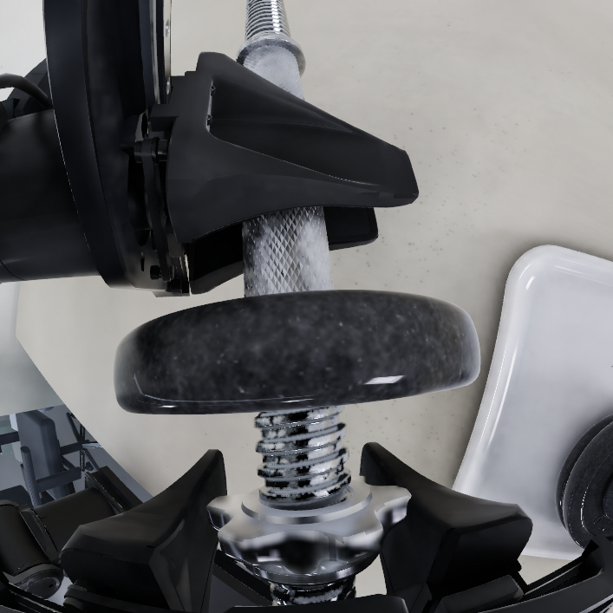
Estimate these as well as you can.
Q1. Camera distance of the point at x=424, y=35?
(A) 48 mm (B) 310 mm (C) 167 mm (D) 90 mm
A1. C

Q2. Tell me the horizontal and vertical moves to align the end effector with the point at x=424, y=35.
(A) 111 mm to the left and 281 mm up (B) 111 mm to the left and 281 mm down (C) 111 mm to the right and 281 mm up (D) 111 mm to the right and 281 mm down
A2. C

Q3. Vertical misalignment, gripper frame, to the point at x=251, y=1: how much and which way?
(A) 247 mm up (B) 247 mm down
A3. A

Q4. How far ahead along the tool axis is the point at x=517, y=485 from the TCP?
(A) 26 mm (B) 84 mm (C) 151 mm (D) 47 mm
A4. A

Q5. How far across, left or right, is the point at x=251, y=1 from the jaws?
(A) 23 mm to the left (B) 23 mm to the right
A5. A

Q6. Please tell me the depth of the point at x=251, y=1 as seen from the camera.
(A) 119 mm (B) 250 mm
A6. A

